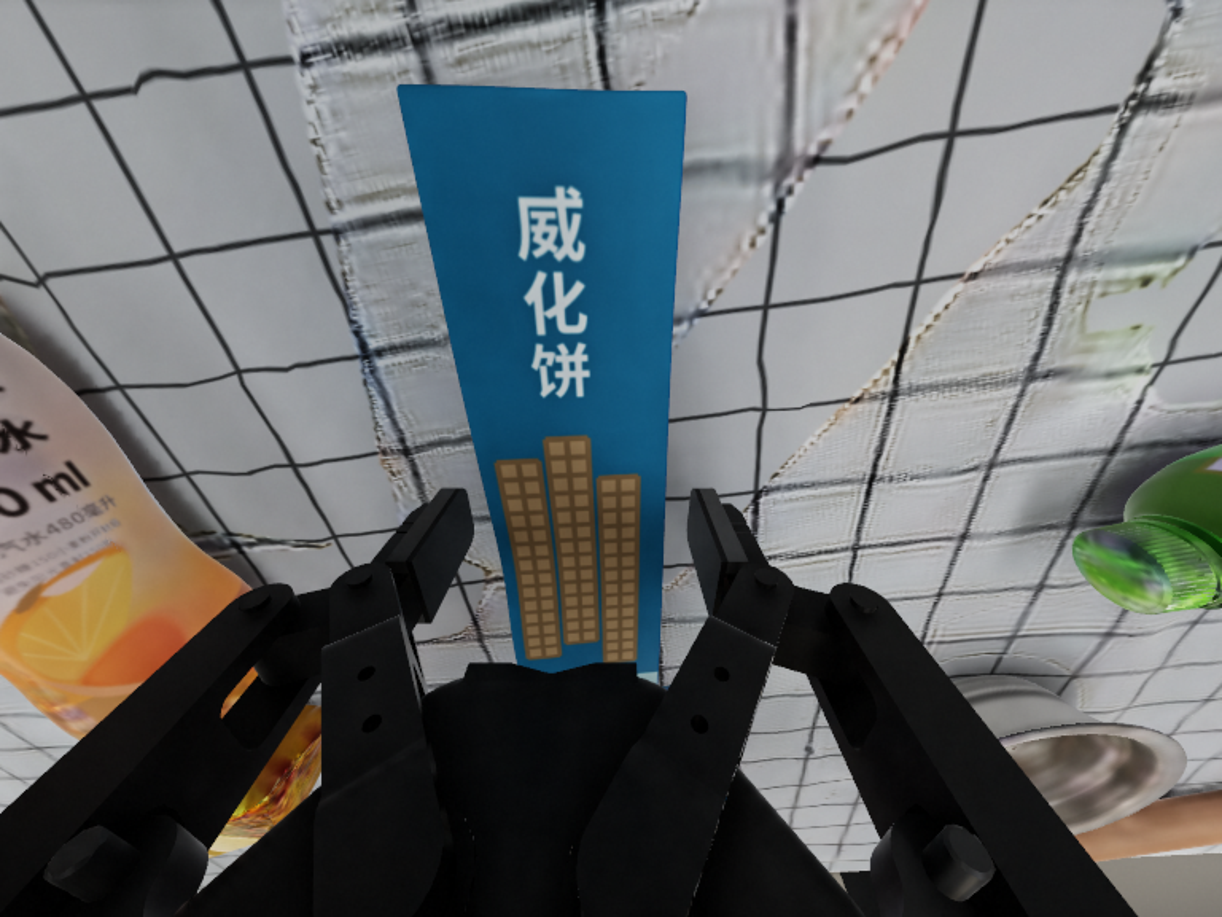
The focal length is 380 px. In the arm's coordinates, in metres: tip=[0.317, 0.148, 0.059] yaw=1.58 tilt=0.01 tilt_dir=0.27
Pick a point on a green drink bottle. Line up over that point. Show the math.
Green drink bottle: pixel (1167, 495)
Going straight down, the gripper lands at: (584, 470)
Gap right in the picture ≈ 0.217 m
Gap up in the picture ≈ -0.002 m
Picture right, in the arm's axes = (cos(yaw), sin(yaw)) = (cos(1.58), sin(1.58)) = (-0.009, 1.000)
Picture up, in the arm's axes = (-sin(yaw), cos(yaw)) = (-1.000, -0.009)
Move = gap right · picture right + gap up · picture up = 0.217 · (-0.009, 1.000) + (-0.002) · (-1.000, -0.009) = (0.000, 0.217) m
New position = tip + move = (0.317, 0.148) + (0.000, 0.217) = (0.317, 0.365) m
Distance to move = √(0.000² + 0.217²) = 0.217 m
Already lined up (within 0.02 m)? 0.217 ≥ 0.02, so no
